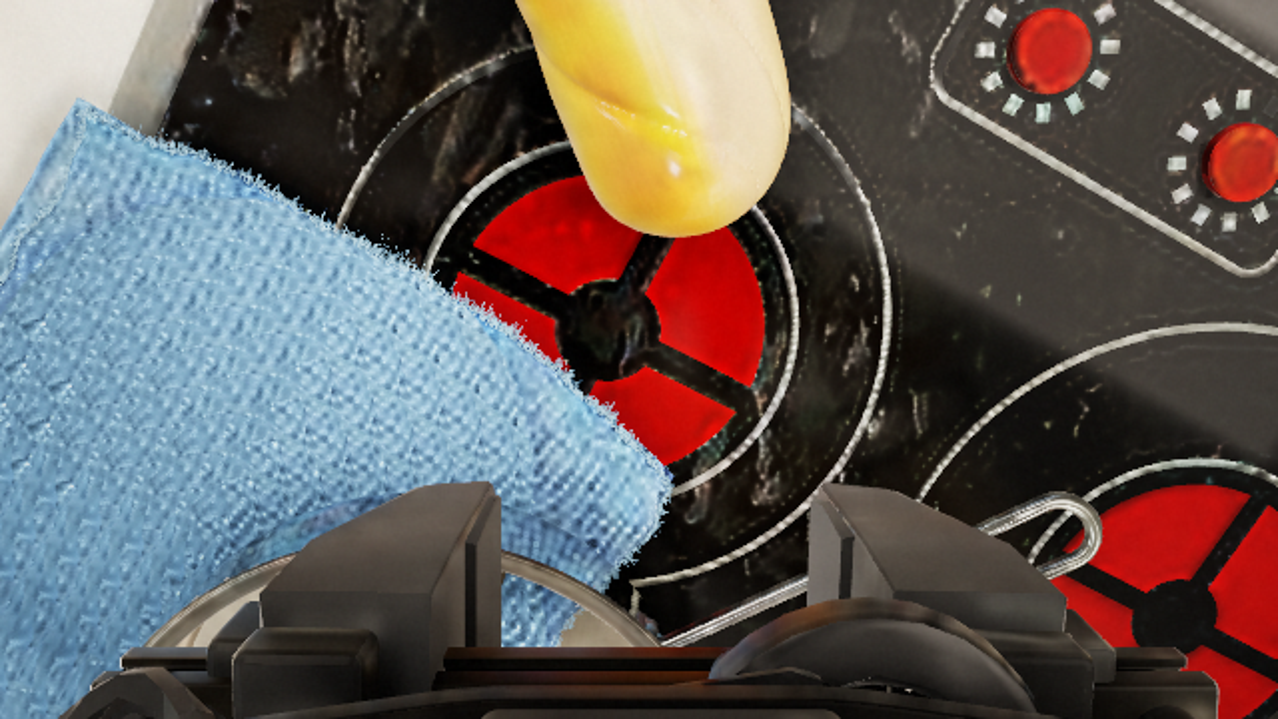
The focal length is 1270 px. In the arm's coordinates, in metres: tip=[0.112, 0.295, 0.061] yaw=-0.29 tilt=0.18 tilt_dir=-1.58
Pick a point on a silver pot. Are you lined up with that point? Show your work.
Silver pot: pixel (578, 562)
Where the gripper would land: (633, 448)
Error right in the image ≈ -0.010 m
Error up in the image ≈ -0.013 m
Image right, in the arm's axes = (cos(yaw), sin(yaw)) = (cos(-0.29), sin(-0.29)) = (0.958, -0.286)
Image up, in the arm's axes = (-sin(yaw), cos(yaw)) = (0.286, 0.958)
Move = error right × image right + error up × image up = -0.010 × (0.958, -0.286) + (-0.013) × (0.286, 0.958) = (-0.013, -0.010) m
Goal = tip + move = (0.112, 0.295) + (-0.013, -0.010) = (0.099, 0.285) m
Length of the move = √((-0.013)² + (-0.010)²) = 0.016 m
Lined up (within 0.02 m)? 0.016 < 0.02, so yes
